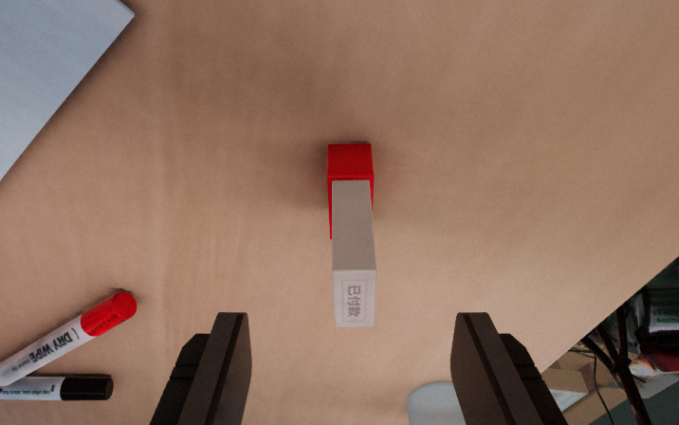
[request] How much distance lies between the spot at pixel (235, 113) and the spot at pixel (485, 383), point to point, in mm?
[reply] 137 millimetres
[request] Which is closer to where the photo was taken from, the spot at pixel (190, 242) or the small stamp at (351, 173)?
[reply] The small stamp at (351, 173)
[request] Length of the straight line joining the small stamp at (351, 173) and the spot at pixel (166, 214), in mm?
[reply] 100 millimetres
